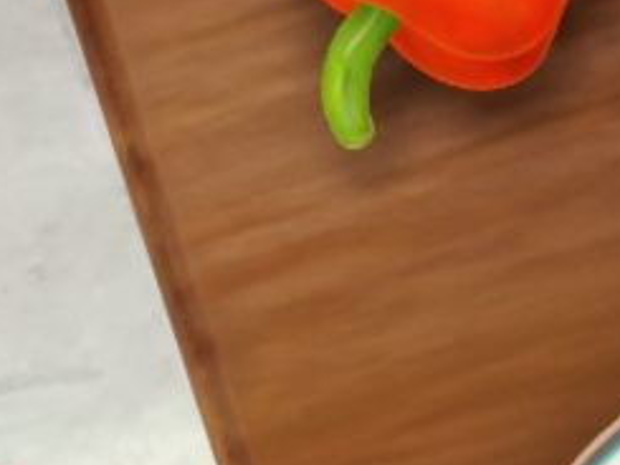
Does point <570, 360> fall at a range of less than 0.2 m from the camera? (yes/no) no
Find which of point <79, 264> and point <598, 44> lies farther from the camera. The more distant is point <79, 264>.
What's the camera depth reading for point <444, 130>? No need to be exact. Approximately 0.27 m.
